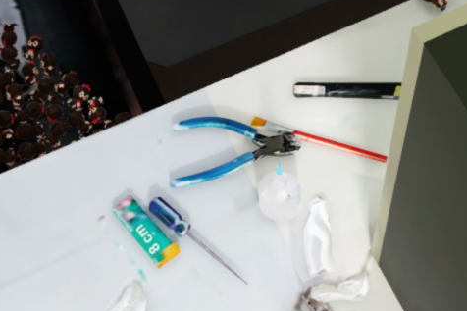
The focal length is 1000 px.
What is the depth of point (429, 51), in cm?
61.6
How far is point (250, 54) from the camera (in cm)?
174.0
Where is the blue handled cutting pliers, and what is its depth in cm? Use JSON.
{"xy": [279, 146], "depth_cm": 102.2}
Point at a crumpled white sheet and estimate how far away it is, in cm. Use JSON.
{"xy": [358, 289], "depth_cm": 95.3}
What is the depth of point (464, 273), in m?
0.727
